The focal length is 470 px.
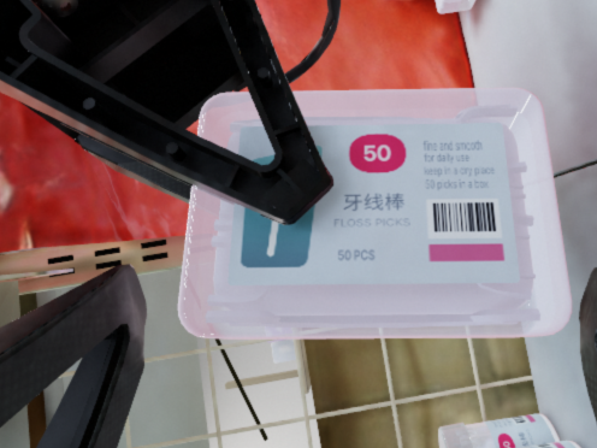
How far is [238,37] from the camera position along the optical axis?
113 mm

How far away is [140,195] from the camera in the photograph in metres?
0.33

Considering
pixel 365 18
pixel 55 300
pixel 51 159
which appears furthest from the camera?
pixel 365 18

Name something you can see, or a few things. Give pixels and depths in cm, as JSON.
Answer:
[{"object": "plastic box", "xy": [392, 217], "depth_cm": 10.0}]

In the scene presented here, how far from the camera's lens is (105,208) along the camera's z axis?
34.1 centimetres

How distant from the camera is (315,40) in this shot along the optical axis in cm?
35.8

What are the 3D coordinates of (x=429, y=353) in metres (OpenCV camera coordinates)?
(0.105, 0.103, 0.376)

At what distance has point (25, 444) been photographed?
0.36 metres

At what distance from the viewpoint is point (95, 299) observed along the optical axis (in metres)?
0.09

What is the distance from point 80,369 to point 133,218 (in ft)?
0.81

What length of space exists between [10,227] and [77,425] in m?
0.29

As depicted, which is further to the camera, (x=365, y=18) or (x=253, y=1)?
(x=365, y=18)

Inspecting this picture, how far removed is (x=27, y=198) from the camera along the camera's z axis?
345 mm

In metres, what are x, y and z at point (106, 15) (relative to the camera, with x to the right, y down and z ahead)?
(-0.046, -0.051, 0.117)

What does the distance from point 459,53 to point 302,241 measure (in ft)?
1.04

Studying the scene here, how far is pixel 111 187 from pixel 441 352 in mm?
274

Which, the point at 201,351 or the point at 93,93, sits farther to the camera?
the point at 201,351

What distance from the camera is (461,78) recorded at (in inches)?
13.92
